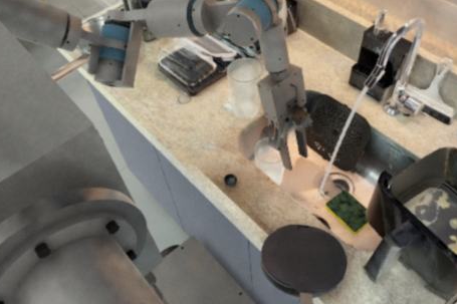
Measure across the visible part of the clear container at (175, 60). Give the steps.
True size: about 15.2 cm
Opposite edges: (164, 45), (206, 76)
Apparent size = sqrt((206 - 164)^2 + (76 - 45)^2) = 52 px
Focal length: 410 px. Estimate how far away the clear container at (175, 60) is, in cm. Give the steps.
Distance from the camera = focal length * true size / apparent size = 410 * 15.2 / 52 = 119.8 cm
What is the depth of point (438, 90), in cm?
99.2
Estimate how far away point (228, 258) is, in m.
1.35
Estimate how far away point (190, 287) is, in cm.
137.9
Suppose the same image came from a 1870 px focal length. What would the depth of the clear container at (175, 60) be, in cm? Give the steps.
Distance from the camera = focal length * true size / apparent size = 1870 * 15.2 / 52 = 546.6 cm
